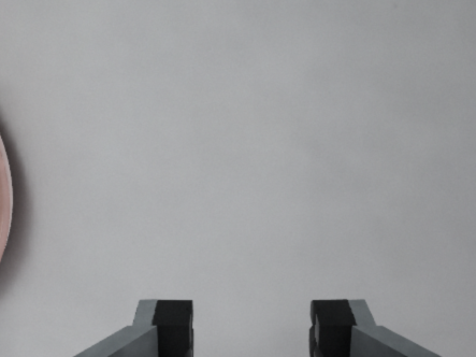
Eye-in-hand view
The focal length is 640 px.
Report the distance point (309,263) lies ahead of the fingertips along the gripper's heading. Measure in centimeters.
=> Around 16.5 cm.
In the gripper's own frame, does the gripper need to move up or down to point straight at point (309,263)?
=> Down.
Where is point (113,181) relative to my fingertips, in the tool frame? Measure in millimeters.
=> 71 mm to the left, 15 mm down and 187 mm forward.
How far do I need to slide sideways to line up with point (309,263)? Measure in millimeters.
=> 39 mm to the right.
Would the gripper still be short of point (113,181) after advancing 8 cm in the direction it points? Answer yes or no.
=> Yes.
